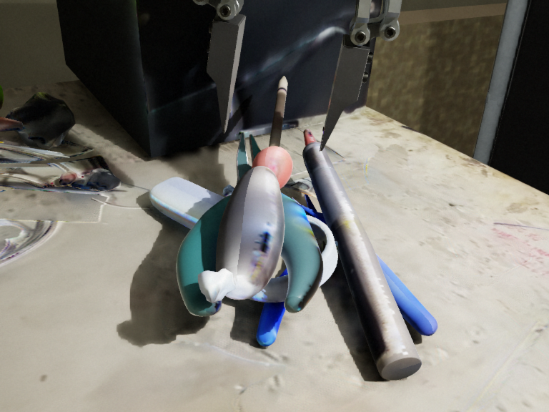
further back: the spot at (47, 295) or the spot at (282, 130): the spot at (282, 130)
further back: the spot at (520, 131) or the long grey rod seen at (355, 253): the spot at (520, 131)
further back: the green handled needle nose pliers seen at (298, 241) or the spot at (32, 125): the spot at (32, 125)
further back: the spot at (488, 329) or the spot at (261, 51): the spot at (261, 51)
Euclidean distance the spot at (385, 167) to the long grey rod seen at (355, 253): 6.5 in
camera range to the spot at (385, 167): 16.9 in
